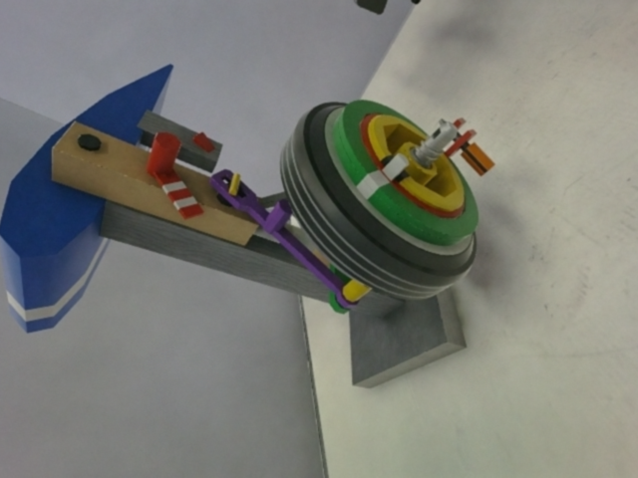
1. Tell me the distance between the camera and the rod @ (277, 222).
The z-distance from the camera to the rod @ (277, 222) is 24.6 centimeters.
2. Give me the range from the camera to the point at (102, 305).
The distance from the camera to the point at (102, 305) is 48.4 centimeters.
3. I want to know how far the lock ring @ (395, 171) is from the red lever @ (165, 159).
From the lock ring @ (395, 171) to the red lever @ (165, 159) it is 14.9 centimeters.
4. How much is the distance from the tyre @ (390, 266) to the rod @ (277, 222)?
Between the tyre @ (390, 266) and the rod @ (277, 222), the distance is 9.2 centimeters.
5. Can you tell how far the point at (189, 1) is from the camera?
The estimated depth of the point at (189, 1) from the camera is 68.2 centimeters.
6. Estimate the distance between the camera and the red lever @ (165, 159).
The depth of the red lever @ (165, 159) is 23.0 centimeters.
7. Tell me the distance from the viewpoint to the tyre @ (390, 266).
The z-distance from the camera to the tyre @ (390, 266) is 19.5 centimeters.
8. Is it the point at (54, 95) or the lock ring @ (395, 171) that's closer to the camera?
From the camera's viewpoint, the closer of the point at (54, 95) and the lock ring @ (395, 171) is the lock ring @ (395, 171).
